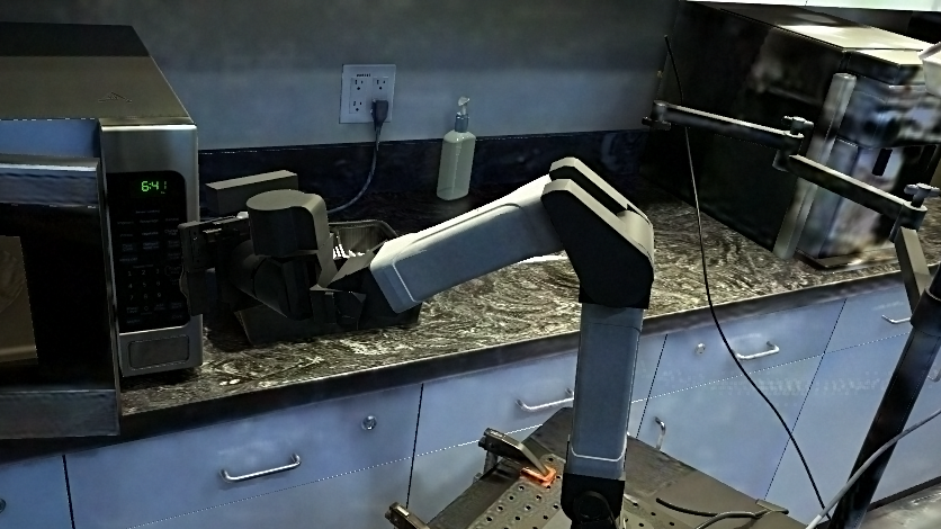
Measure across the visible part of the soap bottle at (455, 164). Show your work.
Actual size ≈ 14.0 cm
Opposite edges: (450, 200), (460, 132)
Size in pixels = sqrt((460 - 450)^2 + (200 - 132)^2) = 69 px
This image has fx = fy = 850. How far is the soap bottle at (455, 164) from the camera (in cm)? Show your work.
Distance from the camera = focal length * actual size / size in pixels = 850 * 14.0 / 69 = 172.5 cm
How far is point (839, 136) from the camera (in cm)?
160.3
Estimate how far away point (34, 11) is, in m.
1.304
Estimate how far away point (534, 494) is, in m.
1.077
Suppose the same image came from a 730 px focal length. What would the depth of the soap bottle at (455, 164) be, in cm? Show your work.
Distance from the camera = focal length * actual size / size in pixels = 730 * 14.0 / 69 = 148.1 cm
